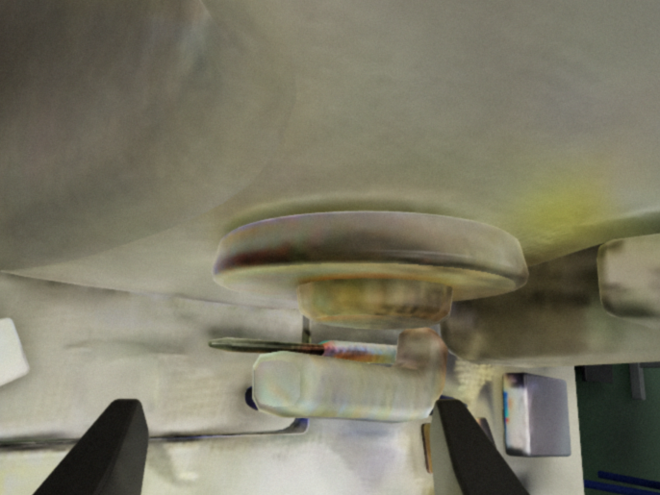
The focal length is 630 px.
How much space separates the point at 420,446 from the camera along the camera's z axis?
0.32 meters

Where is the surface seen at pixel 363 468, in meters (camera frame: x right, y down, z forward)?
(0.015, 0.100, 0.287)

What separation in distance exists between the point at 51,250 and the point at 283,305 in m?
0.11

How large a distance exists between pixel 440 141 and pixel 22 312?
138mm

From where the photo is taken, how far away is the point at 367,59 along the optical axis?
79 millimetres

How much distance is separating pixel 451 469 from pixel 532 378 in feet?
1.07

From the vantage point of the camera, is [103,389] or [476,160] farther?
[103,389]

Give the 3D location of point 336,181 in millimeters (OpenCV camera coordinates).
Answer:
(1, -12, 115)

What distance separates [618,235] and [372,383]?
3.06 inches

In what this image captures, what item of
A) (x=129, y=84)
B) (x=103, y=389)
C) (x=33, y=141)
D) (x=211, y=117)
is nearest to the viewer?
(x=211, y=117)

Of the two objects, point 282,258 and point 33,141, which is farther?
point 33,141

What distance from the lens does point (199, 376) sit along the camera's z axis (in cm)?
22.7

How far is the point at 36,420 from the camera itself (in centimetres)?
18.2

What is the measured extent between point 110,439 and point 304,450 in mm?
179

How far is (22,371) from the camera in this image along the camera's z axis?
0.17 m

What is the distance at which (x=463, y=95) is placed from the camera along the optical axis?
89 mm

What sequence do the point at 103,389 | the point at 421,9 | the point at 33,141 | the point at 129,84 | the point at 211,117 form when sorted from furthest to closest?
the point at 103,389
the point at 33,141
the point at 129,84
the point at 211,117
the point at 421,9

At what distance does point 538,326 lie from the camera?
192mm

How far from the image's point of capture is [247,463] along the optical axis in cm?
23.8

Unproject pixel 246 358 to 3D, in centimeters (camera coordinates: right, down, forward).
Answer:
(-3.2, 4.3, 24.4)

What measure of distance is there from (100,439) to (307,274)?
0.05 m

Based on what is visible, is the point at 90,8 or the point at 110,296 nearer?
the point at 90,8

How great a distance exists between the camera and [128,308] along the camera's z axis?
0.21 metres
